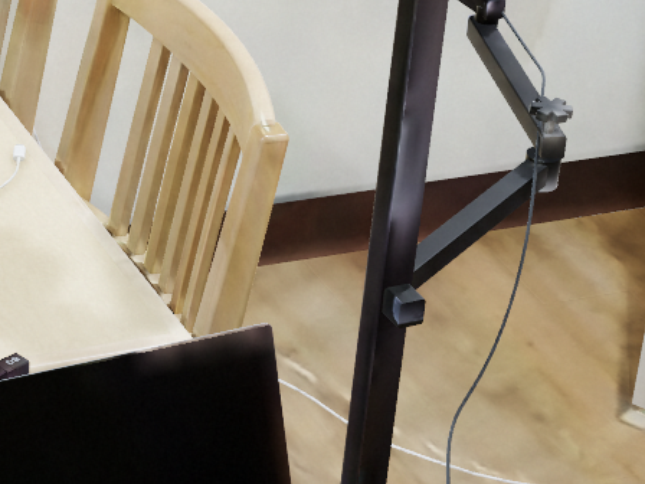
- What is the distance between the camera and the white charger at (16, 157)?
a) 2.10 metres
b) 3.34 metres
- b
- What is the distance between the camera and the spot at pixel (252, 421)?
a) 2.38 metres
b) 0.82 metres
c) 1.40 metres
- a
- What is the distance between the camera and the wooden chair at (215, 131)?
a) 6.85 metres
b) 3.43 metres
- b
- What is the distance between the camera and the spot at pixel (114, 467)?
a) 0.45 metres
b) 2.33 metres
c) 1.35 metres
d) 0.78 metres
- b
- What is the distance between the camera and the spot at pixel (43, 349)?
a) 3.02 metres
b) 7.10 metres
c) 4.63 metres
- a
